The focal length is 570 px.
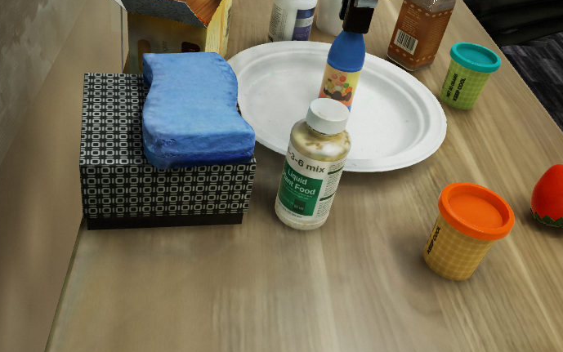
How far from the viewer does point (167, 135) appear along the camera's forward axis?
1.110 feet

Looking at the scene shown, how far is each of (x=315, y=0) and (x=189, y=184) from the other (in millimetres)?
306

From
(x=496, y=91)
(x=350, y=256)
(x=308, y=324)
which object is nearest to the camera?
(x=308, y=324)

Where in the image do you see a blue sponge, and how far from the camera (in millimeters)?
(207, 134), 346 millimeters

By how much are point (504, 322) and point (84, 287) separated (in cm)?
27.7

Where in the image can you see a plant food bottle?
(314, 152)

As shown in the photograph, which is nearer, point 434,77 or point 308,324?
point 308,324

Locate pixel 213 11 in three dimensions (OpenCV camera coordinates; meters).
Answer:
(-0.069, -0.166, 0.573)

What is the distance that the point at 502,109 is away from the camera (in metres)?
0.612

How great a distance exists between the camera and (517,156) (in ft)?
1.794

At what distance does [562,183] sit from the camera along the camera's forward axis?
447 millimetres

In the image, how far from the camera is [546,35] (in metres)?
1.431

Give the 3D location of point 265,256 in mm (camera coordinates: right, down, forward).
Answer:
(-11, 56, 392)

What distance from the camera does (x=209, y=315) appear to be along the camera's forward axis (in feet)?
1.140

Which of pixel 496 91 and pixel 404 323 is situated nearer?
pixel 404 323

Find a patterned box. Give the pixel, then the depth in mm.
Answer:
[118, 193], 363 mm

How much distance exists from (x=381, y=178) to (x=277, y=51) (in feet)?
0.614

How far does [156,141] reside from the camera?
1.110ft

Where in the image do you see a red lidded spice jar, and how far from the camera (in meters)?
(417, 51), 0.626 meters

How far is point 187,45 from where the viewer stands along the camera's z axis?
1.569 feet

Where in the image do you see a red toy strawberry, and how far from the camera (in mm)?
(551,200), 449 mm

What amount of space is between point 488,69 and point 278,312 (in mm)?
345

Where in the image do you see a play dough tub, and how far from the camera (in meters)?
(447, 255), 0.394 meters
